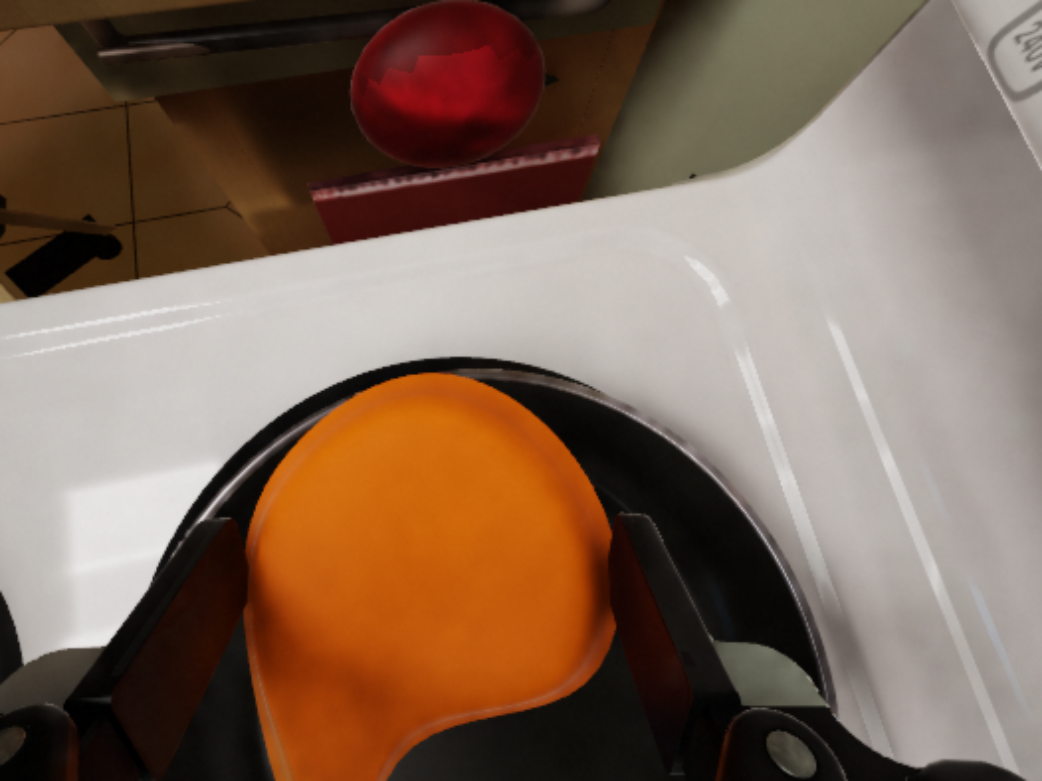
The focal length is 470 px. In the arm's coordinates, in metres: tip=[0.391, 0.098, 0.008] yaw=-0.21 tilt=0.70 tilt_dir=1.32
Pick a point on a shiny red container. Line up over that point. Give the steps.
Shiny red container: at (409, 90)
Going straight down, the gripper lands at: (439, 517)
Error right in the image: about -0.028 m
Error up in the image: about 0.304 m
Image right, in the arm's axes = (cos(yaw), sin(yaw)) = (cos(-0.21), sin(-0.21)) = (0.978, -0.208)
Image up, in the arm's axes = (-sin(yaw), cos(yaw)) = (0.208, 0.978)
Move = error right * image right + error up * image up = -0.028 * (0.978, -0.208) + 0.304 * (0.208, 0.978) = (0.036, 0.303) m
Target = tip + move = (0.391, 0.098) + (0.036, 0.303) = (0.427, 0.401) m
Distance to move = sqrt(0.036^2 + 0.303^2) = 0.305 m
Already lined up (within 0.02 m)? 0.305 >= 0.02, so no
